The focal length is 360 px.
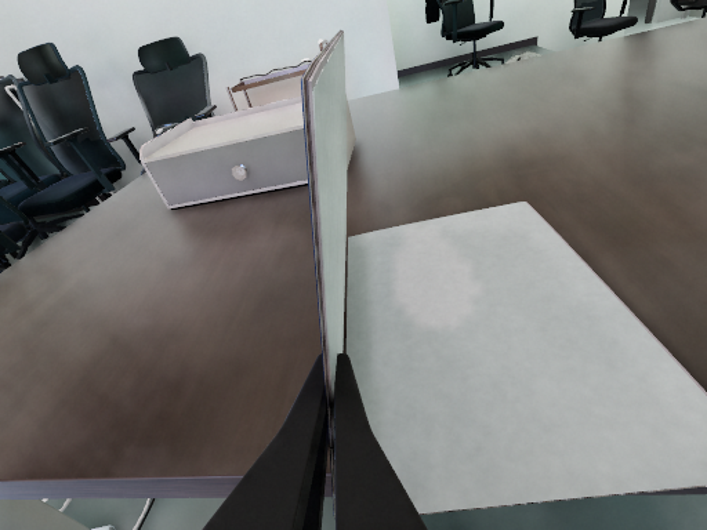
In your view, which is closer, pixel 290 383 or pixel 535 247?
pixel 290 383

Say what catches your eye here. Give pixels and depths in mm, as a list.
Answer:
- white drawer box [178,155]: 427 mm

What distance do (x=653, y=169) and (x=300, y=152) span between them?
0.330m

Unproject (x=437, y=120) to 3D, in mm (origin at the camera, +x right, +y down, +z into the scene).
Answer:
(123, -213, 530)

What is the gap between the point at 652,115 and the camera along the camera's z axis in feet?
1.224

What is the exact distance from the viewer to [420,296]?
0.226 meters

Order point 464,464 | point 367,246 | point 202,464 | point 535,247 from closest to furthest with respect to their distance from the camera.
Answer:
point 464,464 → point 202,464 → point 535,247 → point 367,246

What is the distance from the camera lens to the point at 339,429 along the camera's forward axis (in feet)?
0.256

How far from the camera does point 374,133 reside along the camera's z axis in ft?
1.807

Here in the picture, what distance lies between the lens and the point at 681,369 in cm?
15.2

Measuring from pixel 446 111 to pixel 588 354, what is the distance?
1.586ft

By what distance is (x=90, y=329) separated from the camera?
11.33 inches

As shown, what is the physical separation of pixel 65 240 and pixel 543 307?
0.561 m

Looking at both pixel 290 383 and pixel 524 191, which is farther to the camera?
pixel 524 191

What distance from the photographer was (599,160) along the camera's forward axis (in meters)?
0.320

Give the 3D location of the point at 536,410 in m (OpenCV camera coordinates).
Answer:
(0.077, 0.062, 0.152)

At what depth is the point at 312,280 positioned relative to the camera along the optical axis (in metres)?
0.272

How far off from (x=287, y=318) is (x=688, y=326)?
21.6 cm
